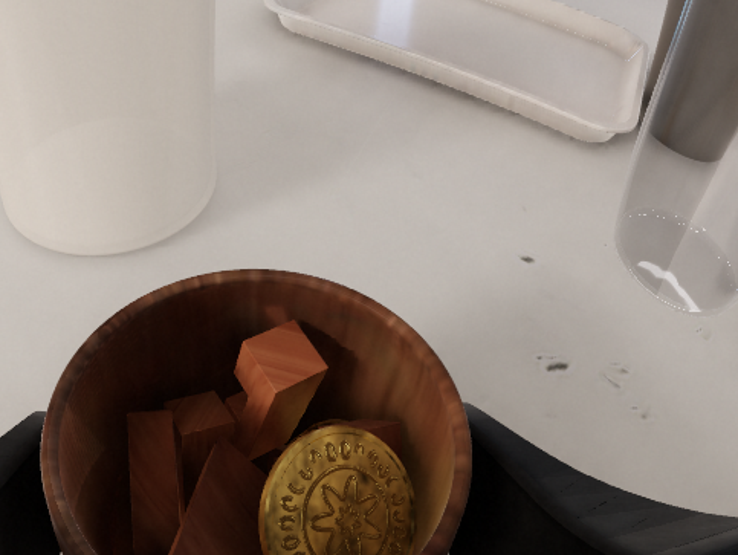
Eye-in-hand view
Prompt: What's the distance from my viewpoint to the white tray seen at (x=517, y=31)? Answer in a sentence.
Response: The range from the camera to the white tray seen at (x=517, y=31) is 0.41 m.

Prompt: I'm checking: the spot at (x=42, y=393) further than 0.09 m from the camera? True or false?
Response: True.

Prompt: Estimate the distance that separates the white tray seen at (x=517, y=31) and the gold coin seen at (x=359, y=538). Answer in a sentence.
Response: Between the white tray seen at (x=517, y=31) and the gold coin seen at (x=359, y=538), the distance is 0.39 m.

